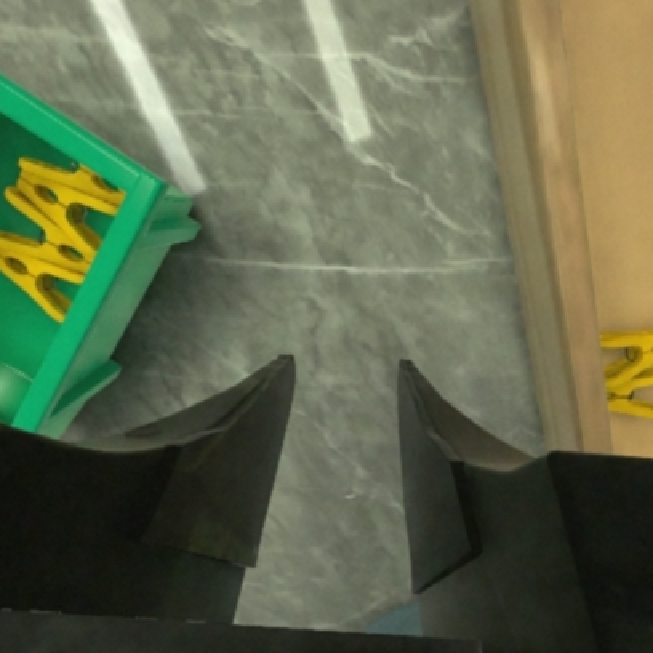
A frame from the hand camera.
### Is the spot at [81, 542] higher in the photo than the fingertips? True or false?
false

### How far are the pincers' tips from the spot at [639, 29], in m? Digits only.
0.218

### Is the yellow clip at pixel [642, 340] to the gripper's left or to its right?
right

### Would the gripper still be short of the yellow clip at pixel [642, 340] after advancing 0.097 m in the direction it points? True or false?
false

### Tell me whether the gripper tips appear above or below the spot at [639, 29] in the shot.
below

